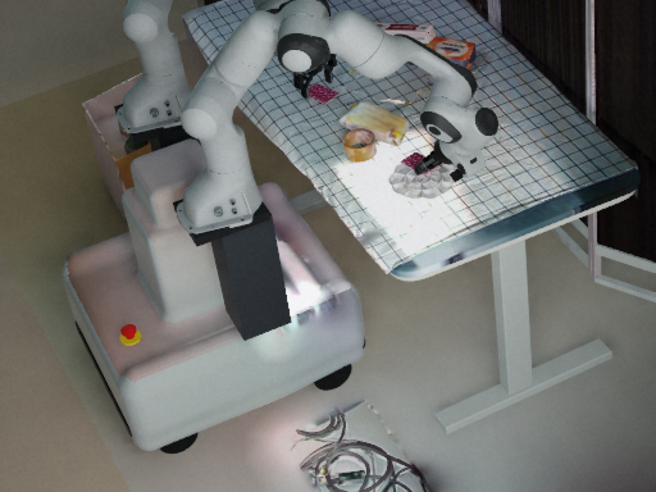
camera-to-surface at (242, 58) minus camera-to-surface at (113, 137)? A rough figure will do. -1.6 metres
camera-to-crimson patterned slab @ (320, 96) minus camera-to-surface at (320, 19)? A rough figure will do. 0.8 metres
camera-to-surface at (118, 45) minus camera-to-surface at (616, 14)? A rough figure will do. 2.0 metres
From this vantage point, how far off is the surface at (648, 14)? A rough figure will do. 4.1 metres
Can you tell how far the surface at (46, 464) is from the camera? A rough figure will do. 4.6 metres
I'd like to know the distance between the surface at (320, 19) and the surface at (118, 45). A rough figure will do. 2.6 metres
